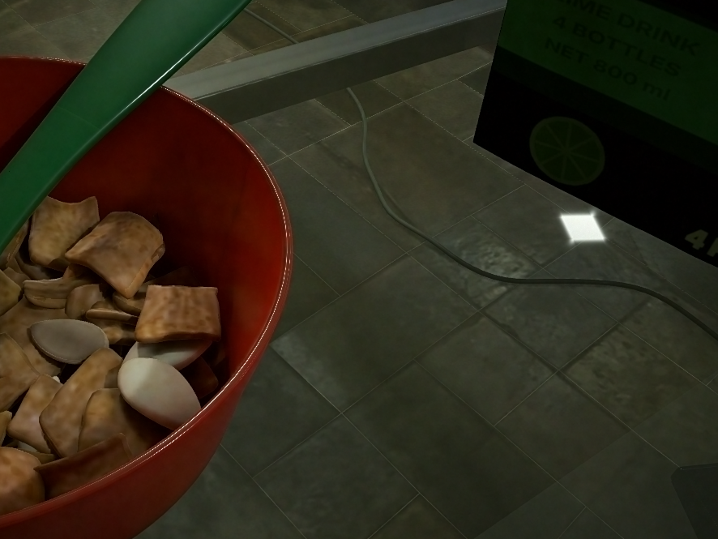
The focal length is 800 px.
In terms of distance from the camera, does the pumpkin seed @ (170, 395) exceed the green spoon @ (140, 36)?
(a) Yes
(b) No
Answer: b
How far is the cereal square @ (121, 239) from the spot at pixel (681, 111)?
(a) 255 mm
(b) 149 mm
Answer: b
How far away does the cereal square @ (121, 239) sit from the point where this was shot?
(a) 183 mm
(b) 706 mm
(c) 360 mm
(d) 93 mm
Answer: a
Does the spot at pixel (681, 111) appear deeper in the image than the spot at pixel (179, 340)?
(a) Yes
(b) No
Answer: a
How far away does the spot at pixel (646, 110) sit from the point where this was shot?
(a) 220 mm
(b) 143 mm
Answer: a
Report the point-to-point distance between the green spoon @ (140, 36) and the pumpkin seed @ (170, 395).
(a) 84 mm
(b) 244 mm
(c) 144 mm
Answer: a
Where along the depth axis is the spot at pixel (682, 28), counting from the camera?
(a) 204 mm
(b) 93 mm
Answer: a
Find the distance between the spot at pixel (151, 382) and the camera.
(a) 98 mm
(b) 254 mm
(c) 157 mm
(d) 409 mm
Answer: c
